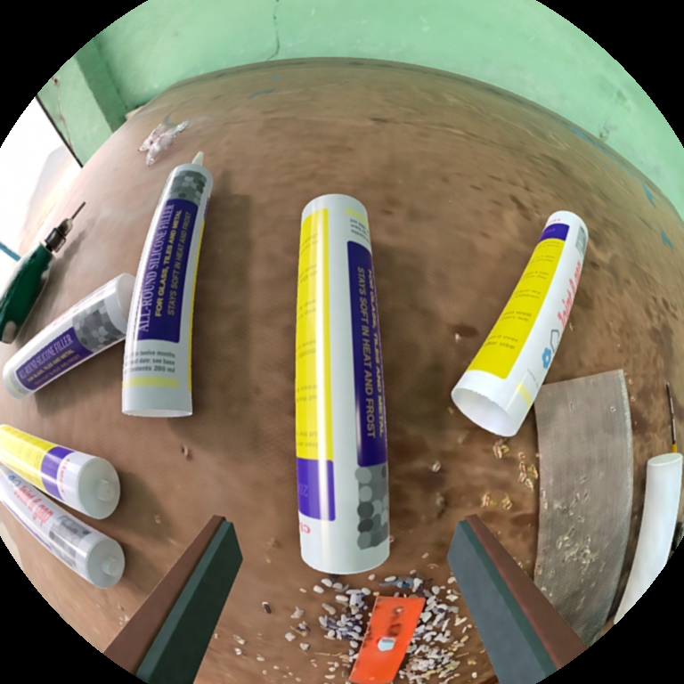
- Measure the sealant tube at (164, 305) to the mesh sheet at (567, 526), straight line. In centimeters, please. Format: JSON
- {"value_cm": 34}
- How far is point (329, 325) from where the picture was taken (centimeters)? Format: JSON
- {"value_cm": 13}
- Point (532, 392) vs the green power drill at (42, 276): is the first one nearer the camera? Format: JSON
- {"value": true}
- How far off is the sealant tube at (164, 305) from whoever took this picture (centimeters)? Format: JSON
- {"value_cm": 14}
- Depth-wise, which is further back, point (70, 339) or point (302, 543)? Format: JSON
- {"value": "point (70, 339)"}
- Is the camera more than 8 cm away from point (535, 391)? Format: JSON
- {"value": true}
- What depth does the camera see the mesh sheet at (567, 526) at (centimeters)? Format: JSON
- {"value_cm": 13}
- Find the real distance, not the image one, between point (70, 339) and the green power drill at (42, 276). In centimeters, please. Format: JSON
- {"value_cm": 20}
